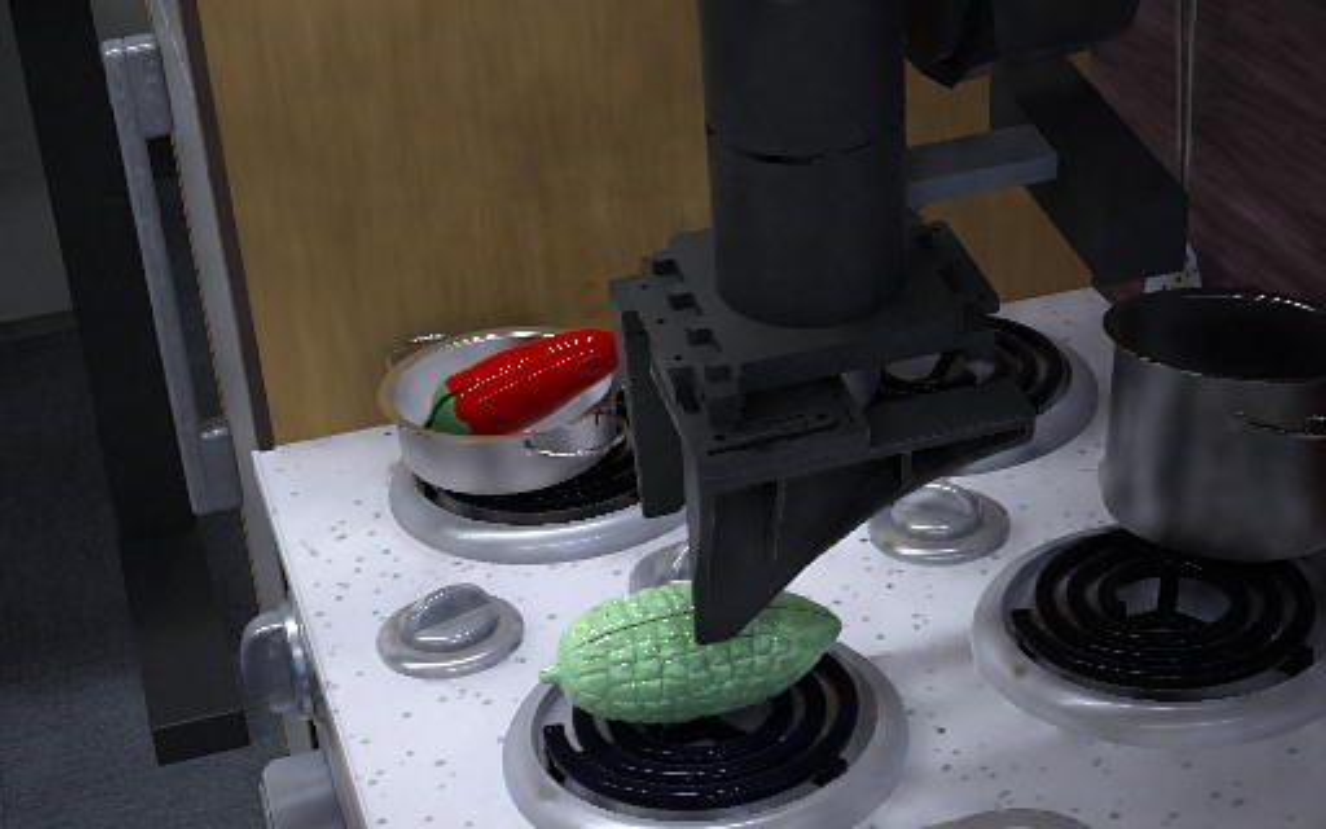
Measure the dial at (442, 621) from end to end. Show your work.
True size ≈ 3.5 cm
Edge pixels: (399, 636), (494, 605)
Size in the image = √((494 − 399)² + (636 − 605)²) = 100 px
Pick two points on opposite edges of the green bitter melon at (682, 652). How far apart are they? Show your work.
True size ≈ 8.5 cm
Edge pixels: (557, 652), (822, 652)
Size in the image = 822 − 557 = 265 px
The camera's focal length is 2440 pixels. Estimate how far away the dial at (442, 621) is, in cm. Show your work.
Distance from the camera = focal length × true size ÷ size in the image = 2440 × 3.5 ÷ 100 = 85.4 cm
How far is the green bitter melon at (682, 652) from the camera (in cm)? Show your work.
Distance from the camera = focal length × true size ÷ size in the image = 2440 × 8.5 ÷ 265 = 78.3 cm
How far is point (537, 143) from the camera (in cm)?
98.5
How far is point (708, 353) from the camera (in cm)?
69.8
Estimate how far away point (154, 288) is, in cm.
122.3
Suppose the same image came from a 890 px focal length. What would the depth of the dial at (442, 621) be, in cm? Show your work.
Distance from the camera = focal length × true size ÷ size in the image = 890 × 3.5 ÷ 100 = 31.1 cm
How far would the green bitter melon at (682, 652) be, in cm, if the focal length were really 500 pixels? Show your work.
Distance from the camera = focal length × true size ÷ size in the image = 500 × 8.5 ÷ 265 = 16.0 cm
